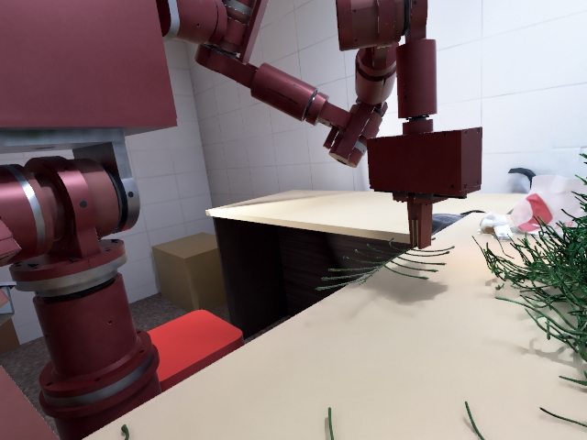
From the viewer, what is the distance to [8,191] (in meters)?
0.33

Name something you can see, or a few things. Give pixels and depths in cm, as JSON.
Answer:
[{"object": "crumpled white wrapper", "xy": [501, 225], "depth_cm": 59.3}]

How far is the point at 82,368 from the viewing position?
0.40 meters

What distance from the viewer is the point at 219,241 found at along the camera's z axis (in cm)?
164.0

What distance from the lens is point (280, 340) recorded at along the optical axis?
34.5 cm

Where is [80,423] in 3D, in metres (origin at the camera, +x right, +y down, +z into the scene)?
(-0.260, 0.248, 0.402)

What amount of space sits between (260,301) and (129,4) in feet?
5.30

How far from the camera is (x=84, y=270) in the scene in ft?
1.25

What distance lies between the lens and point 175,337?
1.05 meters

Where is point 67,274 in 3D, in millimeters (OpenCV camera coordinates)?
(-255, 62, 372)

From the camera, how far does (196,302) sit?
83.03 inches

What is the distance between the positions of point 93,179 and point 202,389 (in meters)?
0.28

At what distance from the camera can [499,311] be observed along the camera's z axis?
0.35 metres

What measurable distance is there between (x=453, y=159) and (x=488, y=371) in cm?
21.7

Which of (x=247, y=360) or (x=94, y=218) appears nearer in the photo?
(x=247, y=360)

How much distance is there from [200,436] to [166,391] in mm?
67

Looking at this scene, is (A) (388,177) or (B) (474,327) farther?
(A) (388,177)

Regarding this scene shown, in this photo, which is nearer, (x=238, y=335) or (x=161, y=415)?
(x=161, y=415)
